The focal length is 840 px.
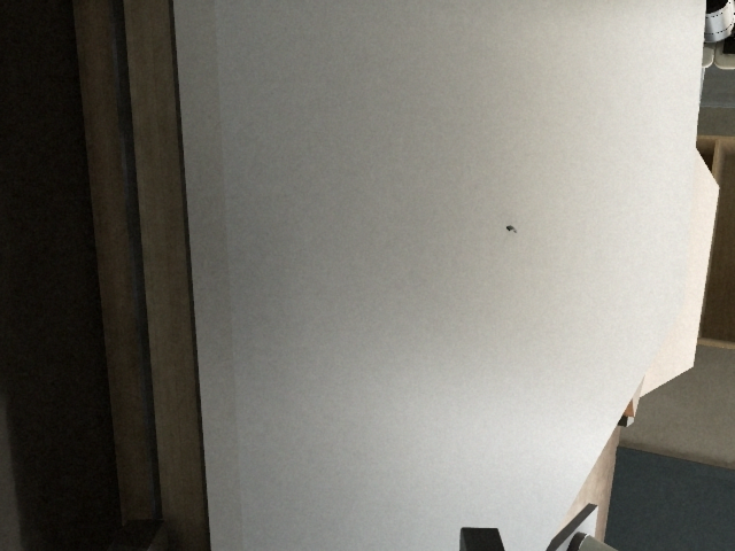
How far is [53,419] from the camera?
0.15 metres

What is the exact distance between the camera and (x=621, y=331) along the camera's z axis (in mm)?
449

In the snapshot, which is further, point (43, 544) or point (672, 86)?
point (672, 86)

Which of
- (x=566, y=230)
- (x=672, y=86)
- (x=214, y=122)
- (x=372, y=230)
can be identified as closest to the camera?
(x=214, y=122)

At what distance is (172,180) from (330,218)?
0.04m

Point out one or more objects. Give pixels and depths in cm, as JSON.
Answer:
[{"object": "grey board", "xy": [132, 318], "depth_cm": 15.6}]

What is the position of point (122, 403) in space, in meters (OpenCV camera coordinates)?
(-0.047, 0.025, 0.162)

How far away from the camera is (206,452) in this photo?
0.13 metres

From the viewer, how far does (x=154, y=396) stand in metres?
0.15

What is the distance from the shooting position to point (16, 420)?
0.14 metres

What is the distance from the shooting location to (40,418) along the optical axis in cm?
14.9

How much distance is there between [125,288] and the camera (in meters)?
0.15

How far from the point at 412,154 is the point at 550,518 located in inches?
8.19

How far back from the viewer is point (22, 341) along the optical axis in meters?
0.14

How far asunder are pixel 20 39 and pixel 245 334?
0.06m

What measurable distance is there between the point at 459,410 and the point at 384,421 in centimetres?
5.0

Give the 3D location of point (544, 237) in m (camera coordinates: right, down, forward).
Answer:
(0.062, -0.014, 0.297)

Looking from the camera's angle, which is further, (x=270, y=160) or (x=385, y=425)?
(x=385, y=425)
